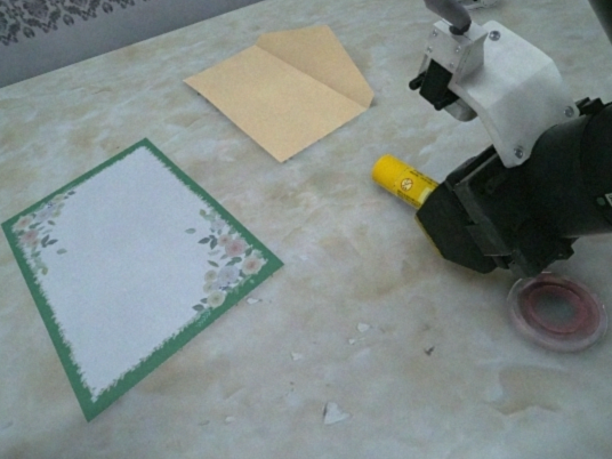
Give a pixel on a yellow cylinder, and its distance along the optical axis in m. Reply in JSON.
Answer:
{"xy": [388, 164], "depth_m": 0.318}

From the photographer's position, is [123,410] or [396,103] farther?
[396,103]

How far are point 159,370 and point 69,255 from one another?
0.15 m

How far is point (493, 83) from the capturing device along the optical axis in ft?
0.65

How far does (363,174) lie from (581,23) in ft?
1.05

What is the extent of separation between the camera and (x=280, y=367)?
255 mm

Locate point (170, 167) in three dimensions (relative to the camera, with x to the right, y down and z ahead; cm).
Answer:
(-13.7, -6.3, 39.9)

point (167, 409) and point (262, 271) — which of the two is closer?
point (167, 409)

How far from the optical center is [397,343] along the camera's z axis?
0.828ft

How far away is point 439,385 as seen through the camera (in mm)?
233

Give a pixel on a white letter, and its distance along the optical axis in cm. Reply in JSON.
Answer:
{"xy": [106, 309], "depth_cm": 30.2}

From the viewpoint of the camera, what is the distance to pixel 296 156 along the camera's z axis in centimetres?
38.0

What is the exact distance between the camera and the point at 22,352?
29.2cm

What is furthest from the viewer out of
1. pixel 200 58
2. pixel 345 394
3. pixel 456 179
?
pixel 200 58

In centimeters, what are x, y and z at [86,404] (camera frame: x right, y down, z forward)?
(-14.5, 11.6, 25.8)

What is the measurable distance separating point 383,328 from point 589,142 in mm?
154

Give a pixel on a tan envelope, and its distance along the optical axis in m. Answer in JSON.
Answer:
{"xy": [296, 69], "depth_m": 0.478}

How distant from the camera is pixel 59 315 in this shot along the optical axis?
30.6 cm

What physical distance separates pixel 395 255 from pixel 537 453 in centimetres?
14.2

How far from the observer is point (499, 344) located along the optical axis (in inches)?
9.54
